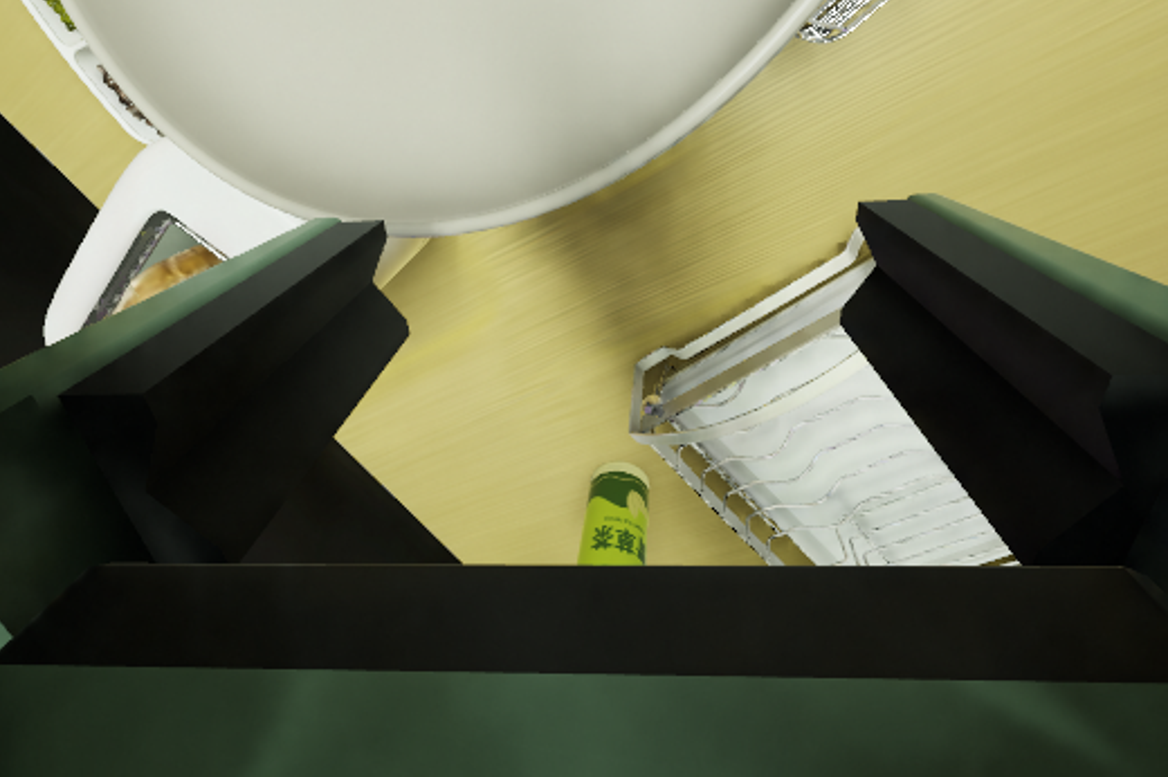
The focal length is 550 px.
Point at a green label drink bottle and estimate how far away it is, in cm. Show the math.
Location: (605, 535)
Edges: (586, 511), (649, 515)
Size in pixels = √((649 - 586)² + (515 - 511)²) = 63 px
Physical size ≈ 6.1 cm
Distance = focal length × physical size / size in pixels = 550 × 6.1 / 63 = 53.3 cm
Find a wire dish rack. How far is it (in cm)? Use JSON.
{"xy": [856, 362], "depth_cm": 32.2}
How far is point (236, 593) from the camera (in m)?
0.026
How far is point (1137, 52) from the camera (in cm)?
33.9
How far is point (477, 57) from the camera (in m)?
0.132
